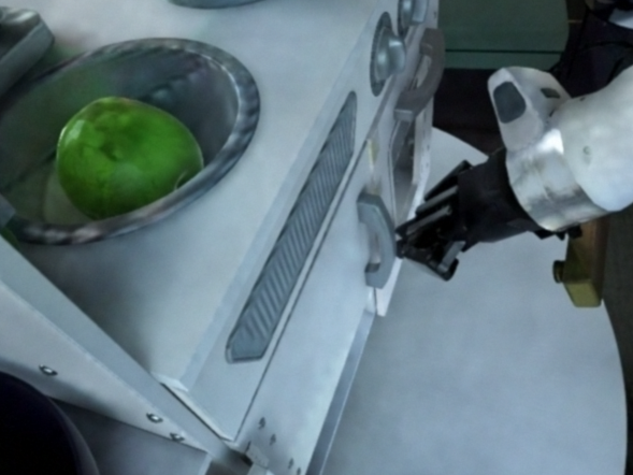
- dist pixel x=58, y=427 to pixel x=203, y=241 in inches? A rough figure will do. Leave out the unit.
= 5
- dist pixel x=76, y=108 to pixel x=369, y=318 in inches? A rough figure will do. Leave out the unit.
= 16
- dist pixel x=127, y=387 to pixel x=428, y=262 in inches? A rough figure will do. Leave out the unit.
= 12
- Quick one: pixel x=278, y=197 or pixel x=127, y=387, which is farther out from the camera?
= pixel x=278, y=197
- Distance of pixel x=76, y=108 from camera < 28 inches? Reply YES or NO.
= YES
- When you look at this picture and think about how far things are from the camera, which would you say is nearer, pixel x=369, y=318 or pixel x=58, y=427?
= pixel x=58, y=427
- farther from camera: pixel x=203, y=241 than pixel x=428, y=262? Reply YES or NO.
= NO
